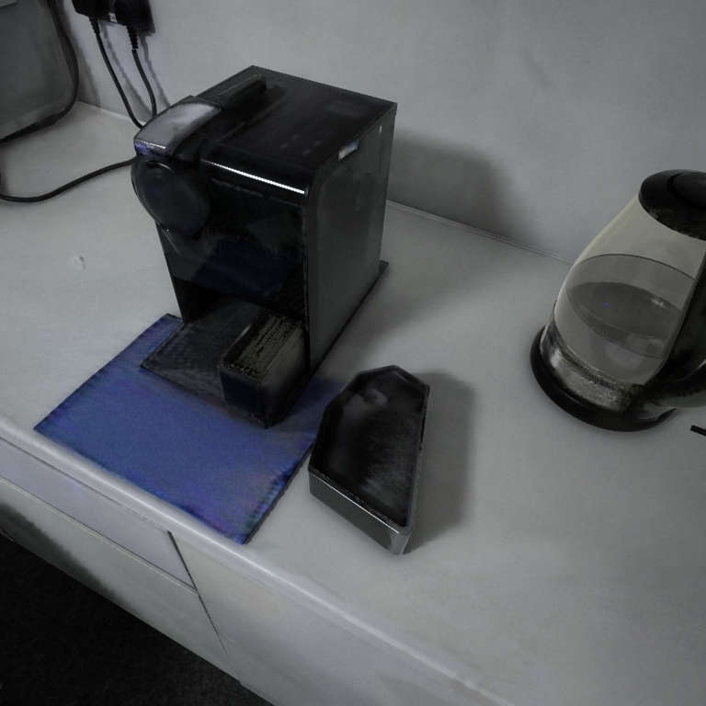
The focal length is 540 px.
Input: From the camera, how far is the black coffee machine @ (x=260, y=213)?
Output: 0.466 m
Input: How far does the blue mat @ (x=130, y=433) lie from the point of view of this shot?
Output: 0.540 m
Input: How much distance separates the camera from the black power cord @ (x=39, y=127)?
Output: 0.934 m
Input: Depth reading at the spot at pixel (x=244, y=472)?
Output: 0.519 m
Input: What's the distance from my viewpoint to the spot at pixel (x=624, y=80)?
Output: 0.602 m
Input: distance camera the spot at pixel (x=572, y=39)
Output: 0.599 m
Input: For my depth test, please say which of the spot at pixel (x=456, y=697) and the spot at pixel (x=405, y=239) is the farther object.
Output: the spot at pixel (x=405, y=239)
